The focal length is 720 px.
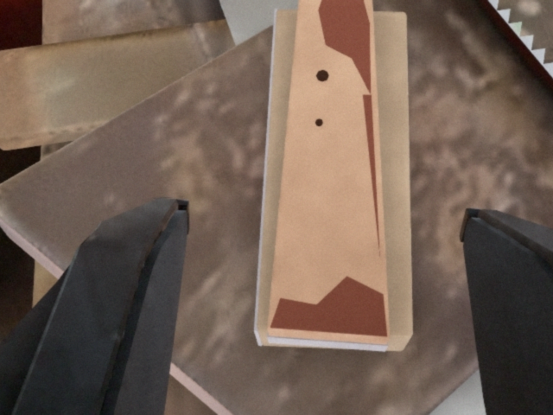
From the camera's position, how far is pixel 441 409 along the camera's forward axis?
162mm

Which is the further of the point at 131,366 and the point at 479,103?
the point at 479,103

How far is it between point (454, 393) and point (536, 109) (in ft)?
0.223

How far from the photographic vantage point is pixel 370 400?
14.0cm

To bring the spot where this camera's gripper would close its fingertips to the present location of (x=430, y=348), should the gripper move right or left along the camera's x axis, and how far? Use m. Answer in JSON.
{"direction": "right", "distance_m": 0.022}

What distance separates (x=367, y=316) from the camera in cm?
11.8

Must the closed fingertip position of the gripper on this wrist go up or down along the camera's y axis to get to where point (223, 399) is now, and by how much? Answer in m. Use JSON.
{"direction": "down", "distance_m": 0.035}

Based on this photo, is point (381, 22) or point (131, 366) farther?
point (381, 22)

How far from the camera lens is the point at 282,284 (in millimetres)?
120

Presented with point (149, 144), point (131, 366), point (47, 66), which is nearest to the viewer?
point (131, 366)

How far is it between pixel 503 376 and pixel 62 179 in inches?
3.95

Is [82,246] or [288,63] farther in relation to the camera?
[288,63]

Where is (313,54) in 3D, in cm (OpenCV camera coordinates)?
(0.7, -2.9, 13.7)

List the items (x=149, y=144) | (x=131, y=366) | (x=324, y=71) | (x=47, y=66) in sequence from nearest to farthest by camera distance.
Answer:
(x=131, y=366)
(x=324, y=71)
(x=149, y=144)
(x=47, y=66)

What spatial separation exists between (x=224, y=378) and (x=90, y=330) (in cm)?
7.6

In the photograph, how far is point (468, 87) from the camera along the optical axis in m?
0.167

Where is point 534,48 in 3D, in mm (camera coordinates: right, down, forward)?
(71, -44, 199)

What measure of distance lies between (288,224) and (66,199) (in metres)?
0.053

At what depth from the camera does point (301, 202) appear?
0.413 ft

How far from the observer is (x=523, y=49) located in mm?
172

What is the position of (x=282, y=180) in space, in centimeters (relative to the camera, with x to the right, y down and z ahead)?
(0.1, -0.5, 12.8)

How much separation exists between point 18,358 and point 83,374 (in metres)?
0.013

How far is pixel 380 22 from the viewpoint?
0.152 meters

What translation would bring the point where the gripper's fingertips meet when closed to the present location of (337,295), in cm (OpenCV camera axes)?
(0.1, 1.3, 0.9)

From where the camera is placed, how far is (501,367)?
89 millimetres

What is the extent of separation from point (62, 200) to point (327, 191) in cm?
5.8

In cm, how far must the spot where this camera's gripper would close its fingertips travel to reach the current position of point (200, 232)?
4.7
